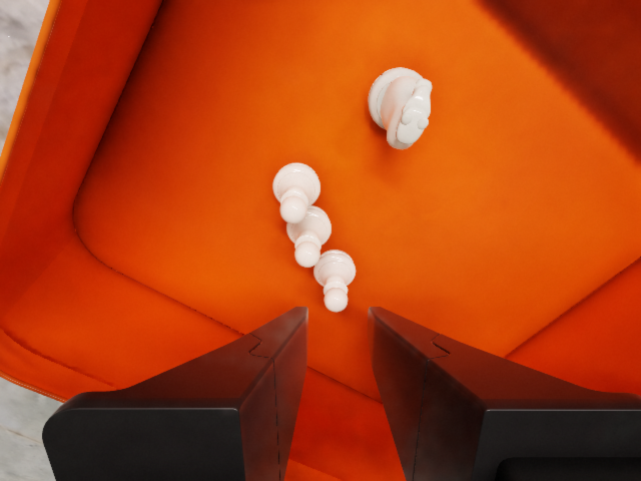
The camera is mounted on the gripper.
What is the distance that the fingertips are from the white chess pawn at (337, 262) in cm? Use a full sentence.
Answer:
Measured from the fingertips, the white chess pawn at (337, 262) is 2.3 centimeters away.
Sideways move to line up with the surface at (217, 115), please. Give it in cm. Use a full sentence.
Answer:
The TCP must translate sideways to align with the surface at (217, 115), by 3.8 centimeters left.
I need the approach-axis distance from the fingertips to the surface at (294, 32). Give it in cm. Use a full sentence.
Answer:
The approach depth from the fingertips to the surface at (294, 32) is about 1.4 centimeters.
Up or down, in the image from the gripper's camera, to point the fingers at the surface at (617, 70)? Use a full sentence.
Answer:
To be aimed dead at the surface at (617, 70), I should move in my camera view up.
Can you confirm the jaws are lined up with the surface at (294, 32) to within 4 centimeters? Reply YES or NO.
Answer:
NO
How far in front of the tool tip does the surface at (617, 70) sit along the approach axis, ignoring sideways offset in cm? Use a full sentence.
Answer:
Along where the gripper points, the separation between its tips and the surface at (617, 70) is 1.6 centimeters.
is the gripper right of the surface at (617, 70)
Reply YES or NO.
Answer:
NO
